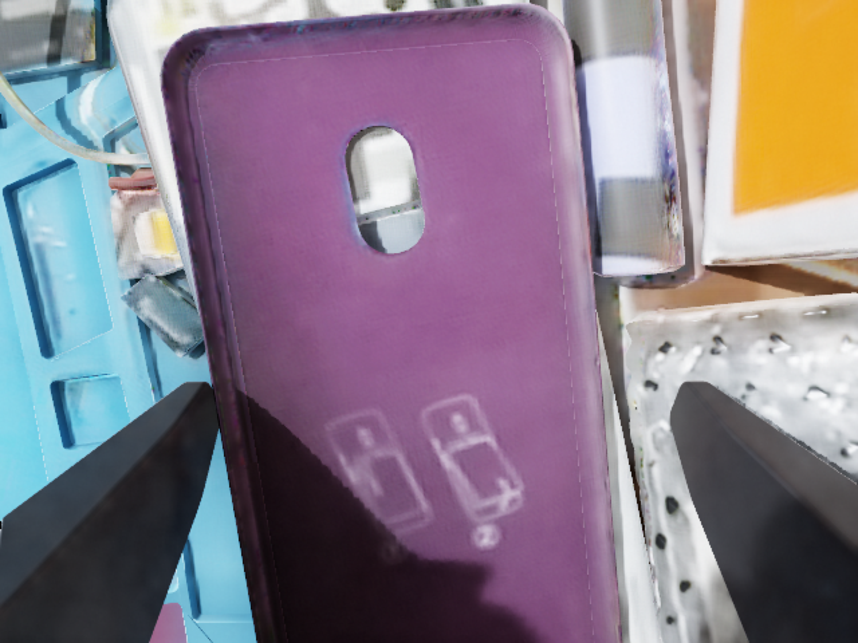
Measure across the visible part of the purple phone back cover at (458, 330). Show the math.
True size ≈ 7.4 cm
Edge pixels: (206, 351), (596, 319)
Size in the image = sqrt((596 - 206)^2 + (351 - 319)^2) = 391 px
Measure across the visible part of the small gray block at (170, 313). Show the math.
True size ≈ 1.8 cm
Edge pixels: (138, 281), (199, 342)
Size in the image = sqrt((199 - 138)^2 + (342 - 281)^2) = 86 px
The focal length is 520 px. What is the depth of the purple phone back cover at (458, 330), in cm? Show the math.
Depth = focal length * true size / size in the image = 520 * 7.4 / 391 = 9.8 cm
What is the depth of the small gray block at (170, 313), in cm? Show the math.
Depth = focal length * true size / size in the image = 520 * 1.8 / 86 = 10.9 cm
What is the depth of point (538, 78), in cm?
9.6
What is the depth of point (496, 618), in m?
0.107
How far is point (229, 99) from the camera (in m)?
0.092
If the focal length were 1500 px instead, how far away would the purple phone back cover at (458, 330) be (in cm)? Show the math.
Depth = focal length * true size / size in the image = 1500 * 7.4 / 391 = 28.4 cm
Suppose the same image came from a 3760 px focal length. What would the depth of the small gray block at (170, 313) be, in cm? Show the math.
Depth = focal length * true size / size in the image = 3760 * 1.8 / 86 = 78.7 cm
